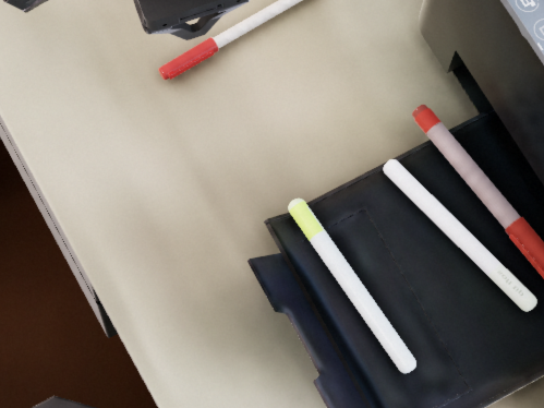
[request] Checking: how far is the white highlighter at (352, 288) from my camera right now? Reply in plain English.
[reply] Somewhere near 83.9 cm.
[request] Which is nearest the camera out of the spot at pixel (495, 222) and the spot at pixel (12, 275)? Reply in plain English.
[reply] Going with the spot at pixel (495, 222).
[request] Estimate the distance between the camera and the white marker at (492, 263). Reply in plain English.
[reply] 84.8 cm from the camera.
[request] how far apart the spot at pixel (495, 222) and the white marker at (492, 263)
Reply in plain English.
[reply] I get 3.6 cm.
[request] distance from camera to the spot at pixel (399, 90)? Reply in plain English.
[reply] About 93.3 cm from the camera.
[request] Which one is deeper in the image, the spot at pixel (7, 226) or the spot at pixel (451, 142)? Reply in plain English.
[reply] The spot at pixel (7, 226), it's more distant.
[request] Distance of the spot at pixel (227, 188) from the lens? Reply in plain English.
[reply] Close to 90.2 cm.
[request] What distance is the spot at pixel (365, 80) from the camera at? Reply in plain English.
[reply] I'd estimate 93.4 cm.
